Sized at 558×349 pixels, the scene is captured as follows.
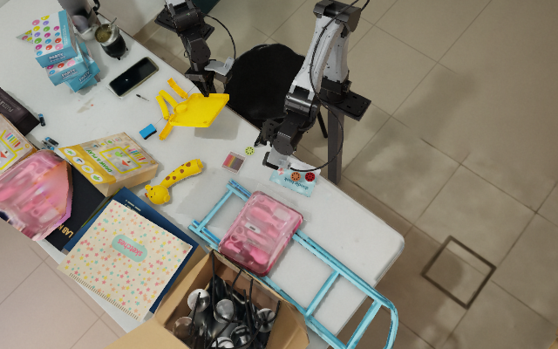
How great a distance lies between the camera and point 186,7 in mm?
1478

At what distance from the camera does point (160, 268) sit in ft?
4.627

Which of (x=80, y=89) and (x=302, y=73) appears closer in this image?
(x=302, y=73)

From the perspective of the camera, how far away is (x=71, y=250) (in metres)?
1.452

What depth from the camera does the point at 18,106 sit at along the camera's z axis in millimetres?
1710

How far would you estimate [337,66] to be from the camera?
4.906ft

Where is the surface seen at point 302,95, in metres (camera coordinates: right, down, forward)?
(0.059, -0.196, 1.312)

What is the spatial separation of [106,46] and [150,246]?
73.9 cm

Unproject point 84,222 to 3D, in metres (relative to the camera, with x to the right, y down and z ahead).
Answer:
(-0.551, 0.137, 1.498)

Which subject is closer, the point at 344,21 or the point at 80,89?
the point at 344,21

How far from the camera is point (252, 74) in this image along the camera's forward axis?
2.003 metres

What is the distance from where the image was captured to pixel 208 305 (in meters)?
1.390

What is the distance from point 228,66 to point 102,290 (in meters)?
0.723

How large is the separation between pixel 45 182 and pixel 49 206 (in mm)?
75

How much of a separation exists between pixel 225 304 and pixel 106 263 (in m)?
0.348

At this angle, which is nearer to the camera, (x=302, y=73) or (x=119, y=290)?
(x=302, y=73)

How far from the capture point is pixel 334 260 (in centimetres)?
148.6

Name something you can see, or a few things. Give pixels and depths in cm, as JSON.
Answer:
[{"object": "light blue box", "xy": [64, 71], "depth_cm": 165.8}, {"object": "pink plastic package", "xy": [31, 188], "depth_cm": 151.4}, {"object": "sketch book", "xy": [139, 264], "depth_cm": 141.9}, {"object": "product box", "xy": [115, 157], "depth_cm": 156.5}, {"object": "storage box", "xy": [197, 256], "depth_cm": 146.6}, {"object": "yellow drawing board", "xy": [188, 115], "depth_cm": 156.9}]
